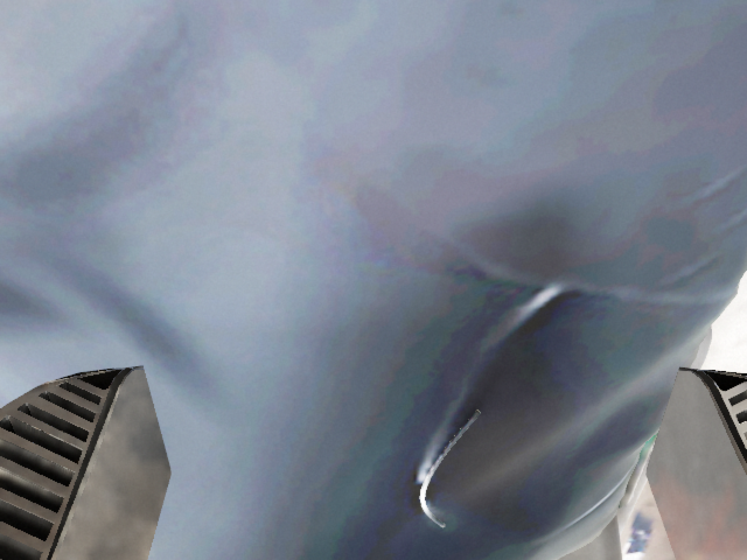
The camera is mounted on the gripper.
how far from pixel column 93, row 243 are the gripper tips right now
Use millimetres. Answer: 67
How far am I from pixel column 222, row 401, measured at the fingertips, in millimetres? Answer: 64
Does the ray from the fingers go within 20mm of pixel column 168, row 257? Answer: nope
